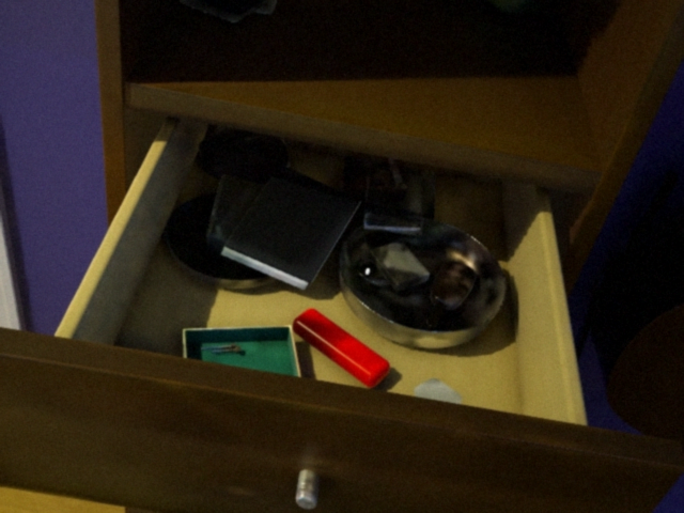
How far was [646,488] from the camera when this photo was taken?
38.7cm

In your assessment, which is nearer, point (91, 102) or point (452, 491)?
point (452, 491)

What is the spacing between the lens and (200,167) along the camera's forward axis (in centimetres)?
68.0

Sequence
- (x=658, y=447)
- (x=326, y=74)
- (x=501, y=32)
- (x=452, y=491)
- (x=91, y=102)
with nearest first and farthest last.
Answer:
(x=658, y=447), (x=452, y=491), (x=326, y=74), (x=501, y=32), (x=91, y=102)

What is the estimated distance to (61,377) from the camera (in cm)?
37.3

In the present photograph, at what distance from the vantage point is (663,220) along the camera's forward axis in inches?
41.45

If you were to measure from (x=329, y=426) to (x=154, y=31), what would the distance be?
35.5cm

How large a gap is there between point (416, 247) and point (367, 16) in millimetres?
204

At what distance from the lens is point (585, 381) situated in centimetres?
127.4

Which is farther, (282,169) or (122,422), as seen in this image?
(282,169)

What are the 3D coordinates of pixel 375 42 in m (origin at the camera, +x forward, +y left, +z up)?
(0.636, -0.027, 0.174)

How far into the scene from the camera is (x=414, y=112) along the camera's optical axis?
0.562 meters

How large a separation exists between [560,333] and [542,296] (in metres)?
0.051

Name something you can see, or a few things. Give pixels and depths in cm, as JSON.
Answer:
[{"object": "red rounded box", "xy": [346, 353], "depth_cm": 52.5}]

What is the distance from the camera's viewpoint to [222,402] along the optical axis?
37.3cm

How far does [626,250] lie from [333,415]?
2.467 feet

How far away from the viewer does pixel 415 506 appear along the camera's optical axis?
41.8 centimetres

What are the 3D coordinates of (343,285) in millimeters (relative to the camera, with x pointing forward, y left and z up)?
(567, -1, -21)
